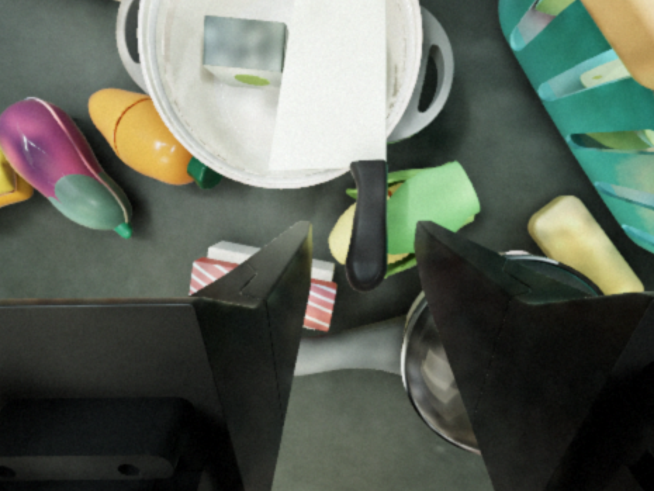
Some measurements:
depth at the toy cleaver seen at (327, 42): 145 mm
more remote of the grey block seen at (234, 40) and the surface at (232, 200): The surface at (232, 200)
nearer item, the purple toy eggplant seen at (33, 121) vs the surface at (445, 65): The surface at (445, 65)
